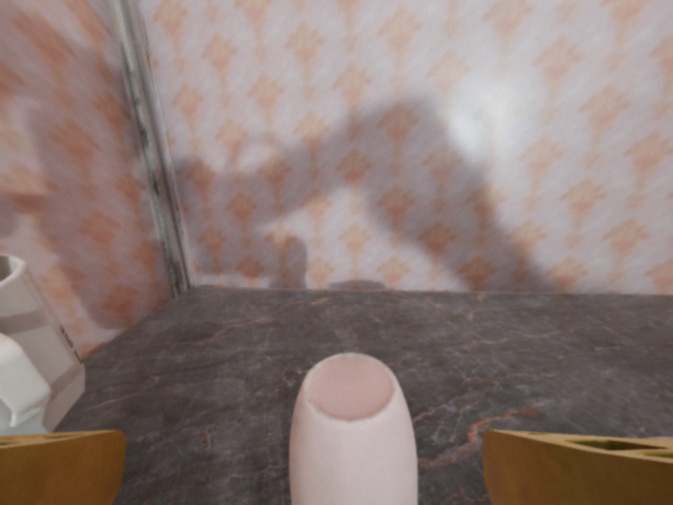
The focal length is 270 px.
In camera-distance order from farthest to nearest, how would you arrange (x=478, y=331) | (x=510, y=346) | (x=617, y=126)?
(x=617, y=126), (x=478, y=331), (x=510, y=346)

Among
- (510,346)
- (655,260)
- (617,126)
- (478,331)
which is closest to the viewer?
(510,346)

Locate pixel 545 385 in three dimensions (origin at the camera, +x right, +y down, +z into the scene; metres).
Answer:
(0.209, 0.133, 0.271)

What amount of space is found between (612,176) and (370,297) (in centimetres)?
40.8

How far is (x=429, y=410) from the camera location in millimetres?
249

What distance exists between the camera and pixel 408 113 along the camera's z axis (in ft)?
1.385

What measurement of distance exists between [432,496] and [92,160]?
0.572 meters

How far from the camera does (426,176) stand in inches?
17.51

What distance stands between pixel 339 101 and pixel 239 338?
391mm

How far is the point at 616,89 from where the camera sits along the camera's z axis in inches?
14.68

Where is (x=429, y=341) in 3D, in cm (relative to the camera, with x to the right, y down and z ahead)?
(11.9, 11.4, 34.6)

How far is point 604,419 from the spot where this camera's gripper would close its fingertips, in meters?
0.303

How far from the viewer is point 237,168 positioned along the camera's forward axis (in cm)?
48.9

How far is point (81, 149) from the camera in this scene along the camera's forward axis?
0.388 meters

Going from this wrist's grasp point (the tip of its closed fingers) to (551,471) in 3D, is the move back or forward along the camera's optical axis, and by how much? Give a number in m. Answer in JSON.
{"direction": "back", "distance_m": 0.021}

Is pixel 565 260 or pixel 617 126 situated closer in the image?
pixel 617 126

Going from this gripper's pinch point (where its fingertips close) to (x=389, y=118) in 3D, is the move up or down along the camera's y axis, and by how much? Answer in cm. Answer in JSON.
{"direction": "up", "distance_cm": 26.5}

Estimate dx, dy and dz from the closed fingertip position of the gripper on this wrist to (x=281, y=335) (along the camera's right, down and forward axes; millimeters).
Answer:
(-68, 62, 303)

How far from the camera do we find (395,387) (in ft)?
0.475

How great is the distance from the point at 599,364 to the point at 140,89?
0.745m

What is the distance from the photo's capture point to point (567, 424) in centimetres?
23.0

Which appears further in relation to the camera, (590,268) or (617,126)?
(590,268)

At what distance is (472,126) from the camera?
0.413m

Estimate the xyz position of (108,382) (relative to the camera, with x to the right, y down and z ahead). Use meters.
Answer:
(-0.254, 0.145, 0.301)

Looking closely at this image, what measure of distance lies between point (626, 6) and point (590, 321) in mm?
412

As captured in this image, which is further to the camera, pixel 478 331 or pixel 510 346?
pixel 478 331

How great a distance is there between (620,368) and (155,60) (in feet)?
2.548
